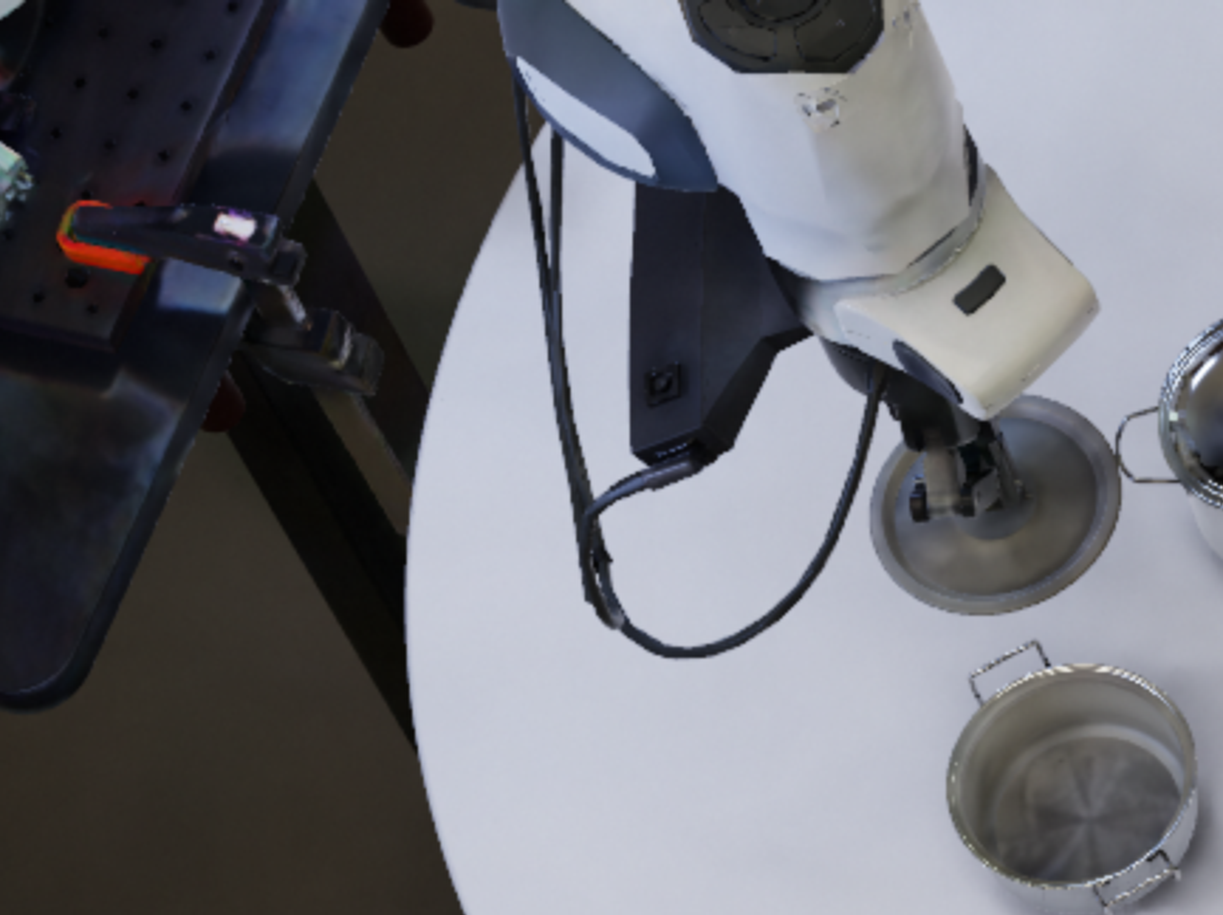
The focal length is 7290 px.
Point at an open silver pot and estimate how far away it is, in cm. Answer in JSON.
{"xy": [1063, 794], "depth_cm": 290.2}
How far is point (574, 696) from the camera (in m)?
2.971
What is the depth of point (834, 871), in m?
2.907
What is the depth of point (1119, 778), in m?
2.901
